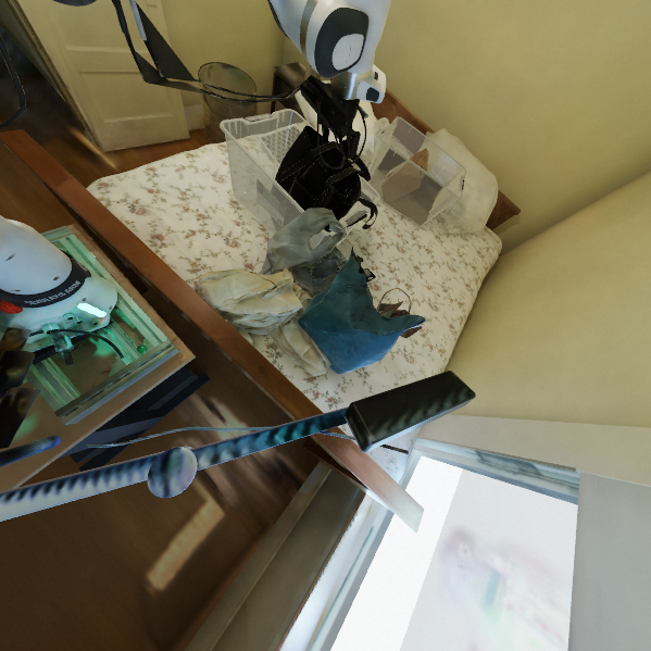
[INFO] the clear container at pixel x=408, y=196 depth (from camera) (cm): 117.5
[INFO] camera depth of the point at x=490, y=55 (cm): 126.2
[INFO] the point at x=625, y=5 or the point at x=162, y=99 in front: point at x=625, y=5
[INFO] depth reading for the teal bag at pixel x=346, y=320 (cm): 56.4
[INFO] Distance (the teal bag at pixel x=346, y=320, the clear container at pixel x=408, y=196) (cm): 104.5
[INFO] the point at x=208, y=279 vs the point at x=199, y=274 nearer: point at x=208, y=279
